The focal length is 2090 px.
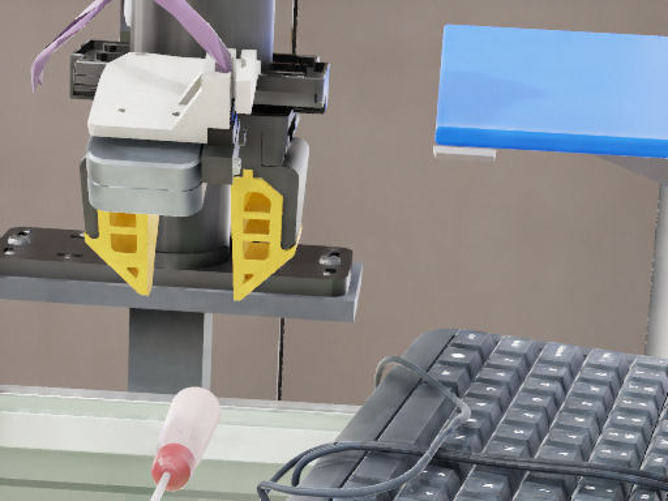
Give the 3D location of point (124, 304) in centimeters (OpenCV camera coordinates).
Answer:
(-11.5, 3.0, 114.2)

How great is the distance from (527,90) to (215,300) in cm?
21.8

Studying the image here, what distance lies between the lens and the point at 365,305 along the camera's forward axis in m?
2.562

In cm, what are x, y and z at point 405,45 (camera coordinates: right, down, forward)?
(8.4, -24.4, 247.7)

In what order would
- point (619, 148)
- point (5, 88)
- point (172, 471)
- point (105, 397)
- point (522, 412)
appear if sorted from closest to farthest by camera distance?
point (522, 412)
point (172, 471)
point (105, 397)
point (619, 148)
point (5, 88)

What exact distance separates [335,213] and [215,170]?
178.9 cm

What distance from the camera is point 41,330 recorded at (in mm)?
2597

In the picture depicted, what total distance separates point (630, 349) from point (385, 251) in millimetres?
324

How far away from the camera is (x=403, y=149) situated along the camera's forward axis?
2509 mm

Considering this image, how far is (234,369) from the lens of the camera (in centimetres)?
259.4

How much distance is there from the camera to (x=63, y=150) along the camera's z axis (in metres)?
2.536

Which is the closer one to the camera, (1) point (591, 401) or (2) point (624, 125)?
(1) point (591, 401)

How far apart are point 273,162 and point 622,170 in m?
1.732

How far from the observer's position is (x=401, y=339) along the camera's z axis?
2.570 metres

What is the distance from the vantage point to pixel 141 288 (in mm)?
849

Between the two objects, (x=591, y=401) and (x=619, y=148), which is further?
(x=619, y=148)

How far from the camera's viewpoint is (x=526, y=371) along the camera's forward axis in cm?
85.7
